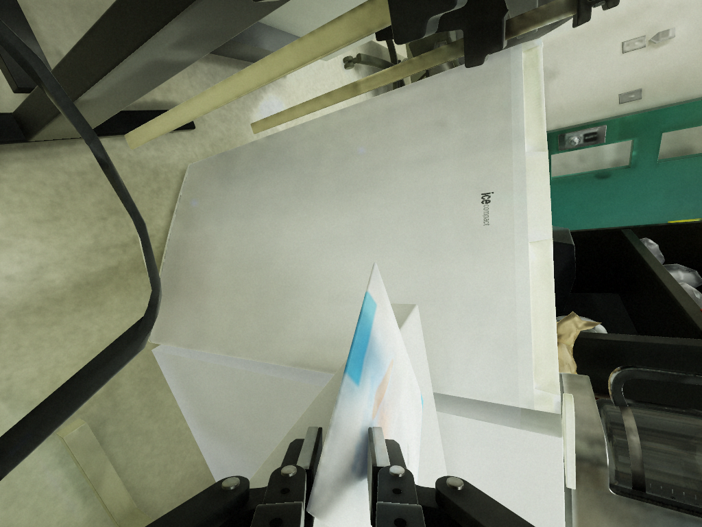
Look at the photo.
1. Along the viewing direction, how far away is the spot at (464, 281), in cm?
37.8
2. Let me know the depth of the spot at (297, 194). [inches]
22.3
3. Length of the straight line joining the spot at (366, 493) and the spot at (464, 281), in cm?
28.2
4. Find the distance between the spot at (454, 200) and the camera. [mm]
407
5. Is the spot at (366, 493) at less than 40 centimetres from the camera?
Yes.
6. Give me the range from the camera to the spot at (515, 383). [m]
0.331
